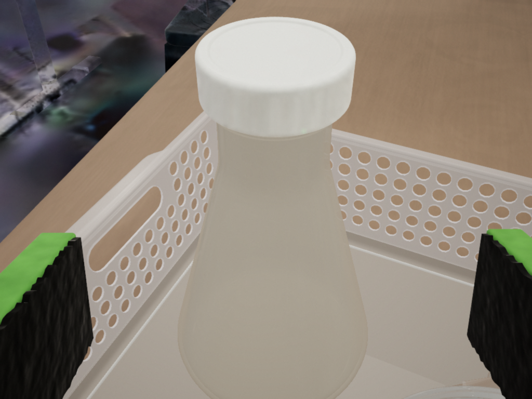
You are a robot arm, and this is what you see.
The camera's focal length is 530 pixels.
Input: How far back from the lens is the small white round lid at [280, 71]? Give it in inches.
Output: About 6.6 inches.
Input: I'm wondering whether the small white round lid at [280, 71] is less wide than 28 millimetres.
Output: no
